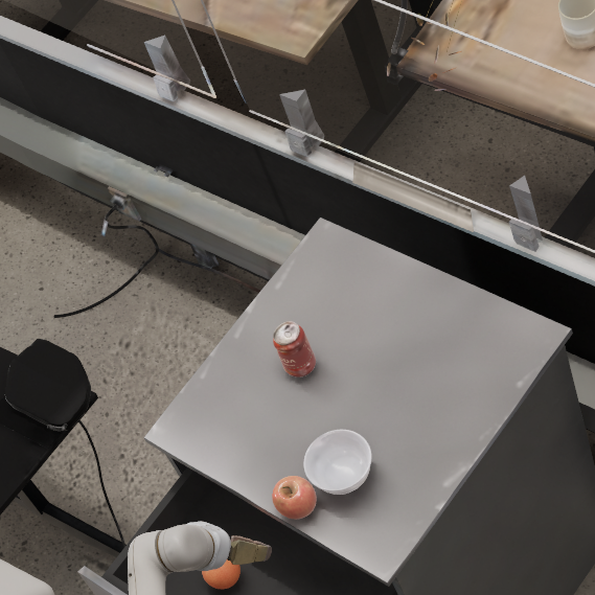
the red soda can @ x=297, y=356 z-depth (metres) = 3.74
the pale tumbler @ x=577, y=30 depth (metres) = 4.17
range to the white bowl @ x=324, y=457 (metres) = 3.67
nearest pick (the black rounded slab @ x=43, y=386, the red apple @ x=287, y=495) = red apple
larger camera distance point x=24, y=309 or point x=189, y=566 = point x=24, y=309
the red soda can @ x=297, y=356 distance from the black rounded slab @ x=43, y=386 (metres) = 0.73
foreground pick, point x=295, y=571 vs point x=42, y=110 = point x=295, y=571
point x=343, y=545 distance from lens (metres) = 3.59
